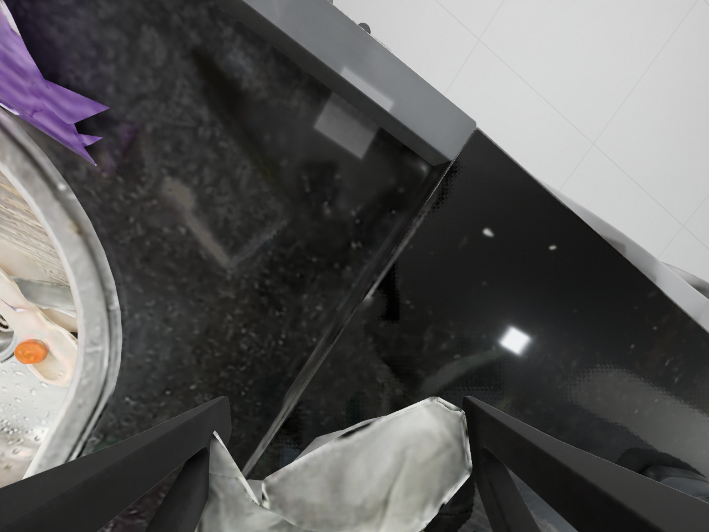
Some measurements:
the spot at pixel (461, 293) distance from viewpoint = 13.1 cm
direct distance the spot at pixel (36, 154)–the purple wavy cloth @ (41, 110) = 2.0 cm
distance between the spot at pixel (707, 24) and the spot at pixel (644, 422) = 178.6 cm
the spot at pixel (71, 235) distance to camera = 12.1 cm
the purple wavy cloth @ (41, 110) compared to the spot at pixel (485, 498), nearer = the spot at pixel (485, 498)
